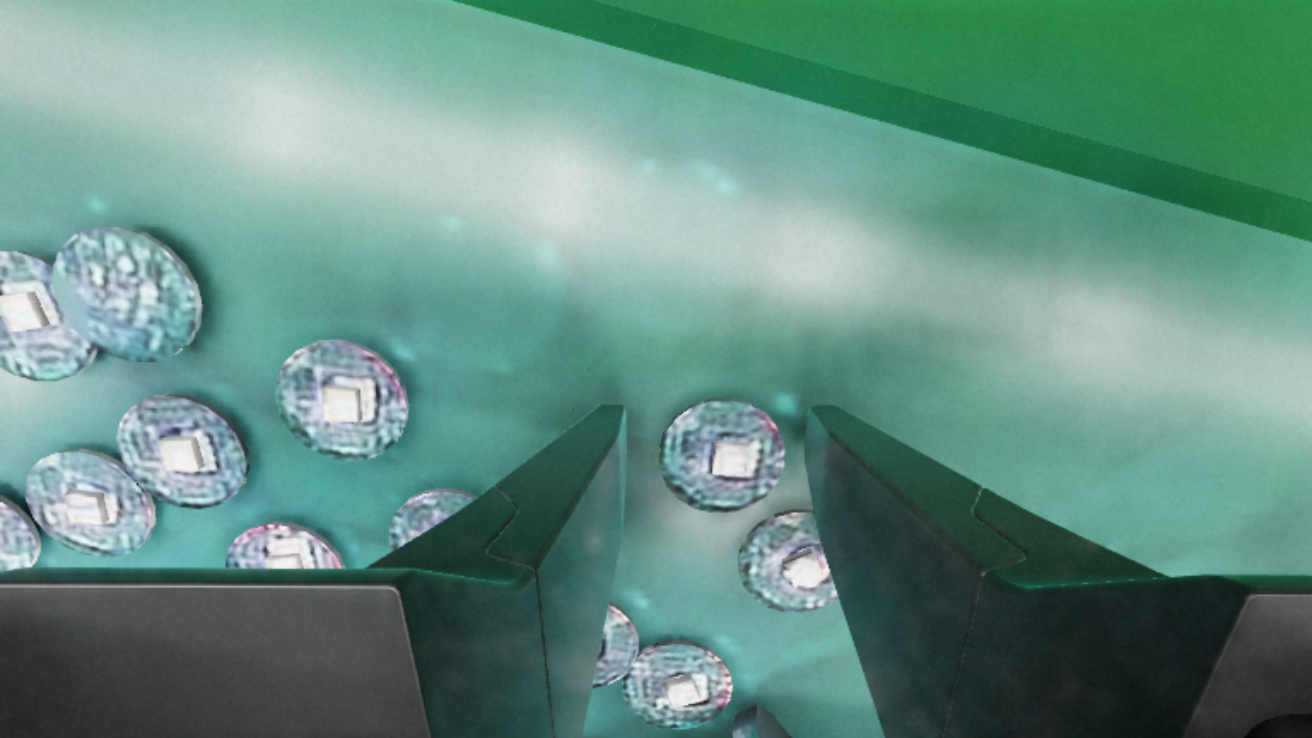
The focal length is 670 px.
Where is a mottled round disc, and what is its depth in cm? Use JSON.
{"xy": [732, 465], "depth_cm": 11.1}
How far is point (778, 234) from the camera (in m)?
0.10
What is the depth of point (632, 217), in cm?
10.1
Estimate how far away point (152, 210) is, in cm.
10.1
